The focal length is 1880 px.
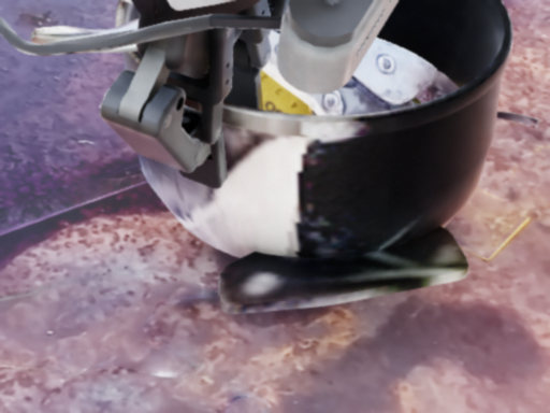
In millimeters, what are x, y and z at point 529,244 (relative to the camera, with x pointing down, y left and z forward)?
(19, -129, 953)

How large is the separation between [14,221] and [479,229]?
236 mm

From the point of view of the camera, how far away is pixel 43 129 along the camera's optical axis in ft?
3.29

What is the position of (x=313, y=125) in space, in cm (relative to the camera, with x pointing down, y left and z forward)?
(-3.5, -1.7, 82.2)

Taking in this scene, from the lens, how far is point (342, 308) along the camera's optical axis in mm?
915

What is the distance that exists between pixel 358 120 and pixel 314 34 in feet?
0.55

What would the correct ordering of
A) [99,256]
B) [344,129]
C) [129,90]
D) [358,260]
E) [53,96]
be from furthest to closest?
[53,96], [99,256], [358,260], [344,129], [129,90]

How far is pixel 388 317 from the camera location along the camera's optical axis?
0.91 meters

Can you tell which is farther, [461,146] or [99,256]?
[99,256]

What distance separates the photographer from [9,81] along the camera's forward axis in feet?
3.38

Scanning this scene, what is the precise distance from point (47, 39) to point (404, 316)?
0.730 feet

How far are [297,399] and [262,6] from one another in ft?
0.63

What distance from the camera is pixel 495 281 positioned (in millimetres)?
933

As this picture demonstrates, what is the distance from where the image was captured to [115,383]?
87.4 cm

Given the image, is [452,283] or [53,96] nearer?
[452,283]

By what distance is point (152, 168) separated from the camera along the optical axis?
2.940 feet

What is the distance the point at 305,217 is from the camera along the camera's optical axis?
33.78 inches

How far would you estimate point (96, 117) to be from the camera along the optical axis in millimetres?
1010

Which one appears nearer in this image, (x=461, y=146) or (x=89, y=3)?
(x=461, y=146)

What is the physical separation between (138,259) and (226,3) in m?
0.24

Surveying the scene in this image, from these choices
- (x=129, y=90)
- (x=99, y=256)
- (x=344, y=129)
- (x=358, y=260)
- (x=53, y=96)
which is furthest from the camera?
(x=53, y=96)

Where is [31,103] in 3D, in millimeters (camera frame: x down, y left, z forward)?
(-55, 131, 1016)

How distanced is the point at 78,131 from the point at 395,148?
0.23 m
